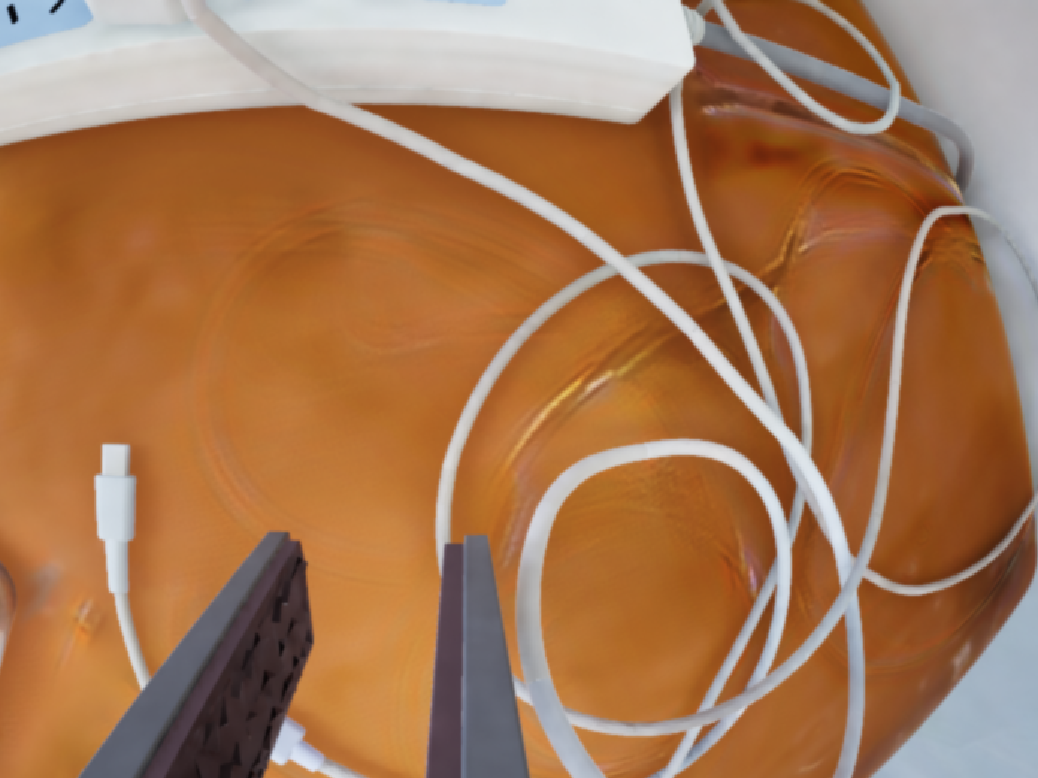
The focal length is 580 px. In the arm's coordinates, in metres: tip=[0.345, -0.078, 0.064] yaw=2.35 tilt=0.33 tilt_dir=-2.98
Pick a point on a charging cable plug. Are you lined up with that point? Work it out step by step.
Charging cable plug: pixel (115, 498)
Going straight down, the gripper lands at: (369, 544)
Gap right in the picture ≈ -0.057 m
Gap up in the picture ≈ 0.010 m
Picture right, in the arm's axes = (cos(yaw), sin(yaw)) = (cos(2.35), sin(2.35)) = (-0.703, 0.711)
Picture up, in the arm's axes = (-sin(yaw), cos(yaw)) = (-0.711, -0.703)
Move = gap right × picture right + gap up × picture up = -0.057 × (-0.703, 0.711) + 0.010 × (-0.711, -0.703) = (0.033, -0.048) m
Target = tip + move = (0.345, -0.078) + (0.033, -0.048) = (0.378, -0.126) m
Length of the move = √(0.033² + (-0.048)²) = 0.058 m
Lined up (within 0.02 m)? 0.058 ≥ 0.02, so no
